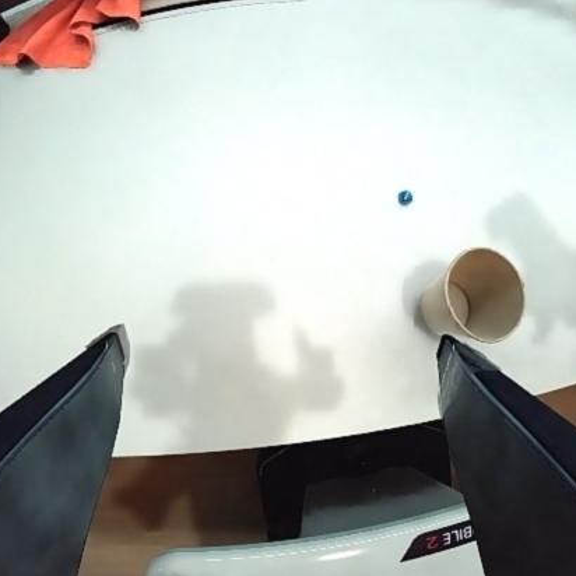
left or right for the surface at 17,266 left
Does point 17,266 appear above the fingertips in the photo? yes
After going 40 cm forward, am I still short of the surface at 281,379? no
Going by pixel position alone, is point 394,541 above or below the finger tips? below
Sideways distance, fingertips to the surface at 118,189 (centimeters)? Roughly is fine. 18 cm to the left
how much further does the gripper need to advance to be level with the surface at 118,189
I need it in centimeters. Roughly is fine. 31 cm
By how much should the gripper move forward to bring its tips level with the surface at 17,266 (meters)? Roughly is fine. 0.26 m
